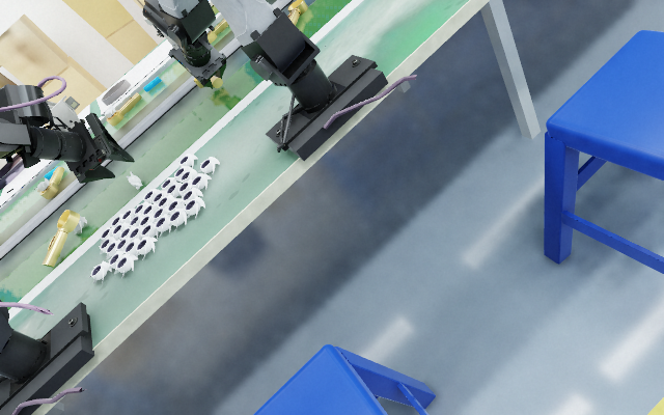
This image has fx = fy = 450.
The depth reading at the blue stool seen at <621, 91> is 0.8 metres.
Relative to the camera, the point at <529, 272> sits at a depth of 1.2 metres.
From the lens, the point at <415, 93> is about 1.9 metres away.
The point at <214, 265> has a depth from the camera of 1.9 metres.
